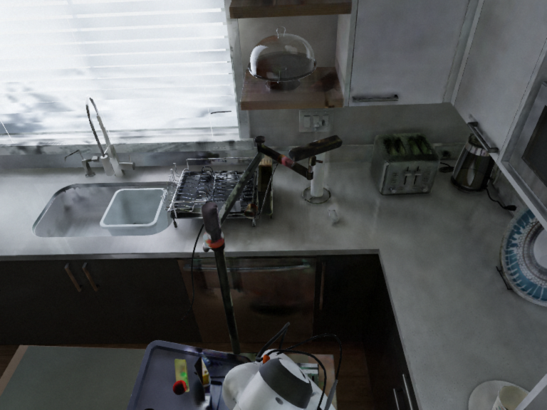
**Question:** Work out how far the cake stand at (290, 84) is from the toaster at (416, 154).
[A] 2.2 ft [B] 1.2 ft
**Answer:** A

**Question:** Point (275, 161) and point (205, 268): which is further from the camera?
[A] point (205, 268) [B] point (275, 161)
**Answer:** B

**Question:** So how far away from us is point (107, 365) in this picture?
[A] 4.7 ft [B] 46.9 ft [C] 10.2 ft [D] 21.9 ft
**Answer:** A

